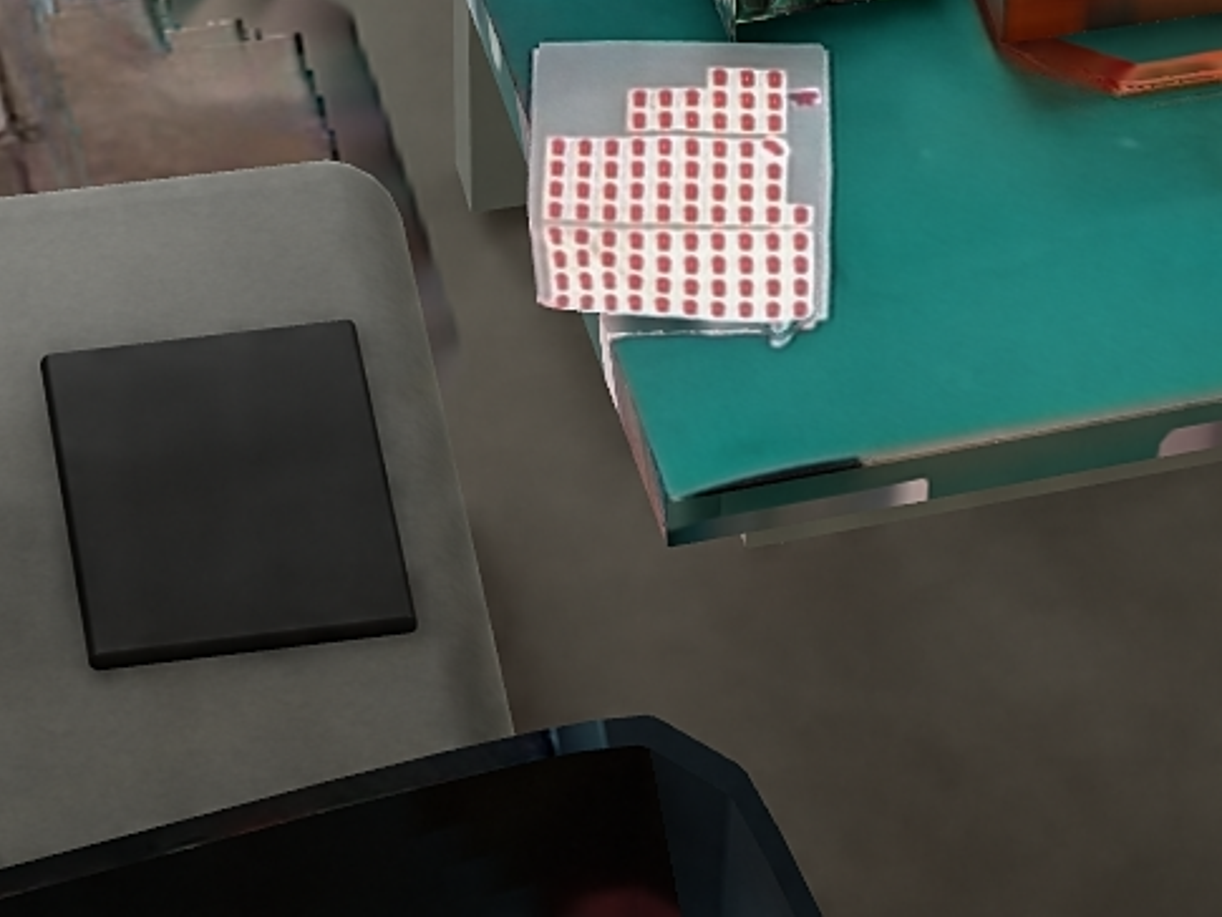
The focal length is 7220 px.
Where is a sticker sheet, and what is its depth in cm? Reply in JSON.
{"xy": [623, 182], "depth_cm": 266.7}
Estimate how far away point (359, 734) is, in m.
3.214
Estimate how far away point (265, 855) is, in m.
2.922
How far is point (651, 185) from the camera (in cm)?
266.6
